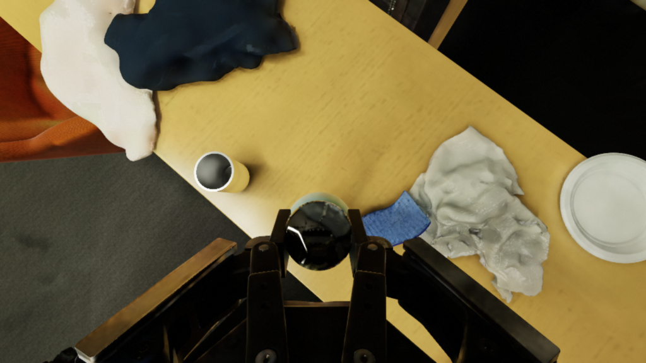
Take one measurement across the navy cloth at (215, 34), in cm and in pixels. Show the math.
Actual size ≈ 28.1 cm
Edges: (118, 54), (285, 20)
Size in the image = √((285 - 118)² + (54 - 20)²) = 170 px
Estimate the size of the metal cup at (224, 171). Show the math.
Actual size ≈ 9.0 cm
Edges: (194, 170), (249, 173)
Size in the image = √((249 - 194)² + (173 - 170)²) = 55 px
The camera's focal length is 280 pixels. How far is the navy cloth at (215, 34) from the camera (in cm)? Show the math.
Depth = focal length × actual size / size in the image = 280 × 28.1 / 170 = 46.3 cm
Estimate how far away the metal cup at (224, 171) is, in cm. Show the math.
Depth = focal length × actual size / size in the image = 280 × 9.0 / 55 = 45.8 cm
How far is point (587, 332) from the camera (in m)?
0.428
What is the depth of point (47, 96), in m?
0.805
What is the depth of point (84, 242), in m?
1.247
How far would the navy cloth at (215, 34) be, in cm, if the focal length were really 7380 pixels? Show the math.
Depth = focal length × actual size / size in the image = 7380 × 28.1 / 170 = 1219.9 cm
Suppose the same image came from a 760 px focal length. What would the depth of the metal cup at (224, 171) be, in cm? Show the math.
Depth = focal length × actual size / size in the image = 760 × 9.0 / 55 = 124.4 cm
